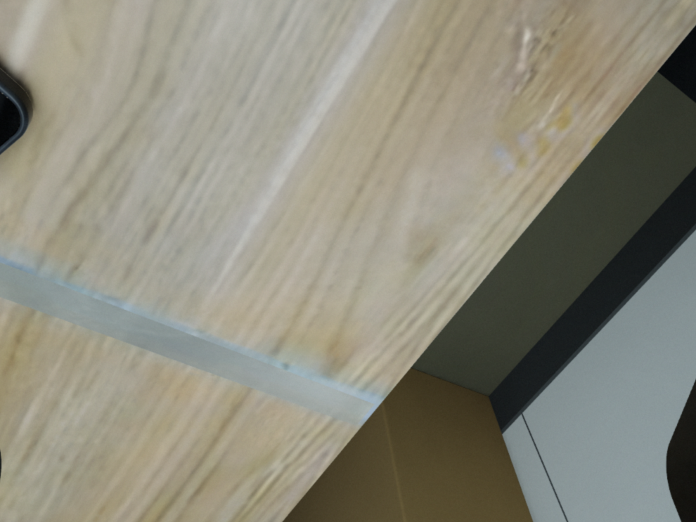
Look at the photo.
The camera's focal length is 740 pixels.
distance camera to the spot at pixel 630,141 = 1.32 m
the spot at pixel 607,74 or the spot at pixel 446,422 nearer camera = the spot at pixel 607,74
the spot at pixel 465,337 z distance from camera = 1.56 m
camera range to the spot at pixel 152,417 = 0.38 m
